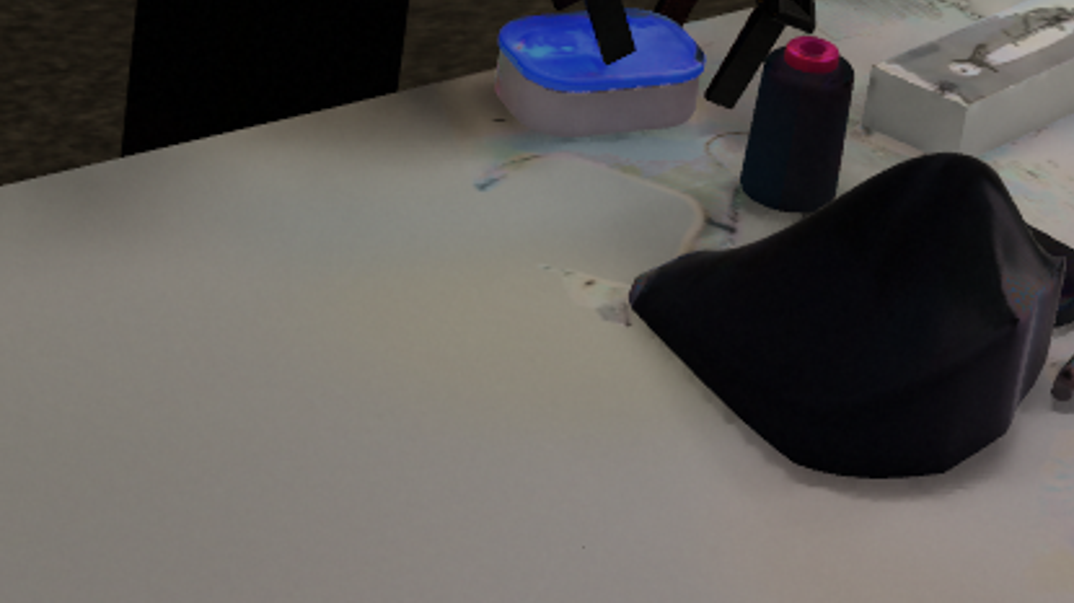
Input: From end to end, how long is the black yarn cone at (785, 102)?
Output: Somewhere around 0.12 m.
Input: Camera distance of the black yarn cone at (785, 102)?
Output: The camera is 3.56 m from the black yarn cone at (785, 102).
Input: Does the black yarn cone at (785, 102) stretch wider than 0.03 m?
Output: Yes.
